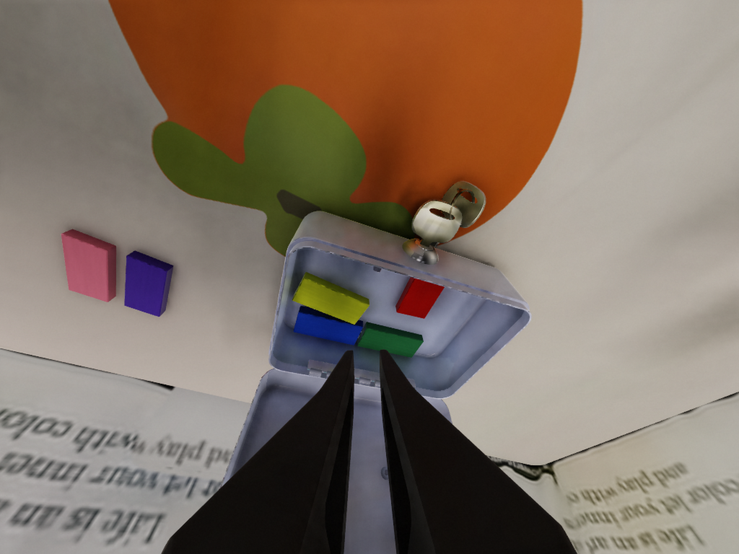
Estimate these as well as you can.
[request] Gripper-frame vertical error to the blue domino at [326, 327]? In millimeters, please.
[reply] Down: 21 mm
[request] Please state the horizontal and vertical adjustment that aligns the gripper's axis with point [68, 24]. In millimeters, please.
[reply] Left: 107 mm / up: 126 mm
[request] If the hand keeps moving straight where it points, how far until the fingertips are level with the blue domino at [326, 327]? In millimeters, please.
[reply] ~52 mm
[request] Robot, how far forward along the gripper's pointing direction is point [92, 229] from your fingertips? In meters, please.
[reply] ~0.052 m
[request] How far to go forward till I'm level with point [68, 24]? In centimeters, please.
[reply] ~3.6 cm
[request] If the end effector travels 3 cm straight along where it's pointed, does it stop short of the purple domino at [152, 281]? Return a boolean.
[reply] True
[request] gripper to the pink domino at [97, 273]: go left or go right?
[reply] Left
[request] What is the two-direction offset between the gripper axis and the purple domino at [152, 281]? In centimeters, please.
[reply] Left: 13.0 cm / up: 1.6 cm
